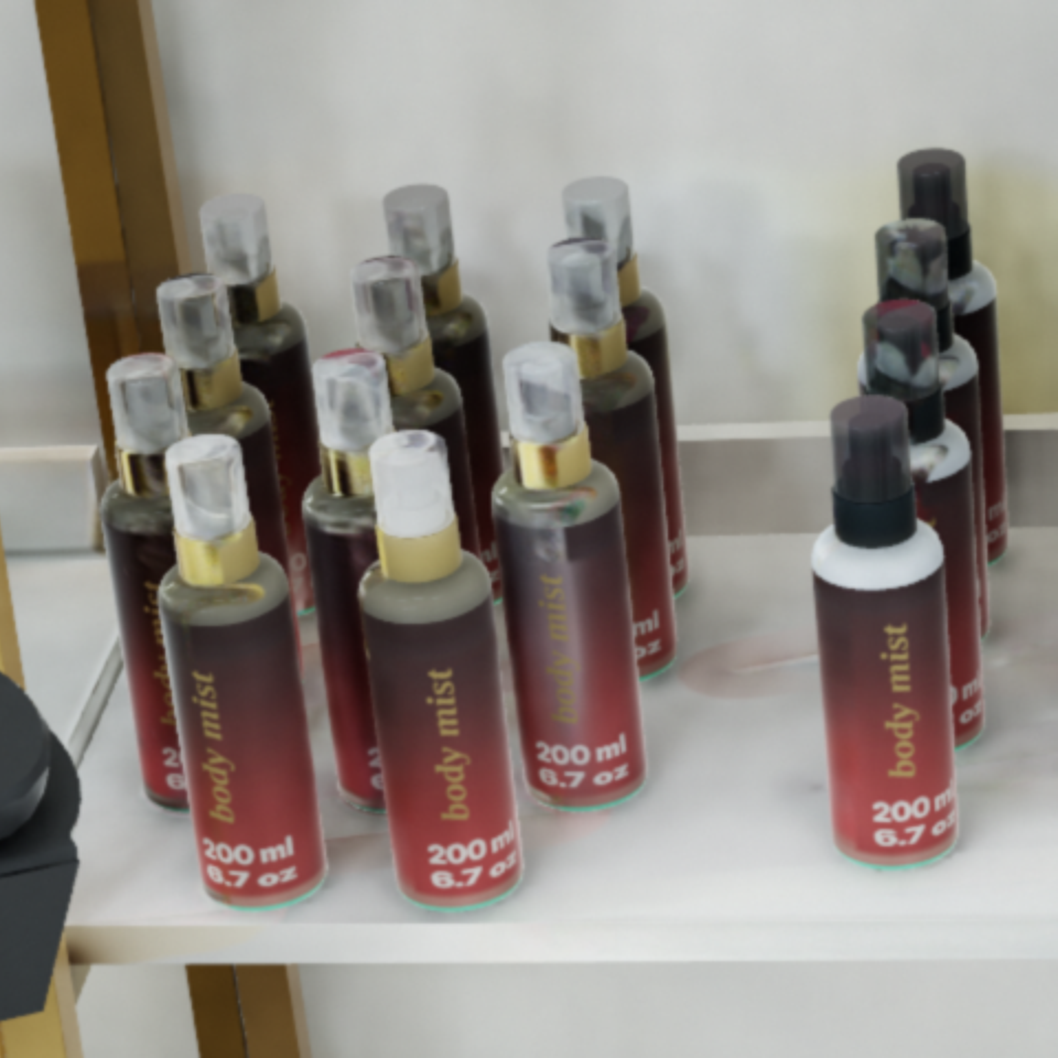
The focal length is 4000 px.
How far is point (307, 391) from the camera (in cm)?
166.0
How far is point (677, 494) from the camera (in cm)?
165.4
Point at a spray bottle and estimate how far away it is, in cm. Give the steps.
Pixel: (589, 635)
Endpoints: (539, 342), (588, 810)
Size in pixels = √((588 - 539)² + (810 - 342)²) = 471 px
Real size ≈ 18.5 cm
Depth = focal length × real size / size in pixels = 4000 × 18.5 / 471 = 157.1 cm
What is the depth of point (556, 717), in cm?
150.7
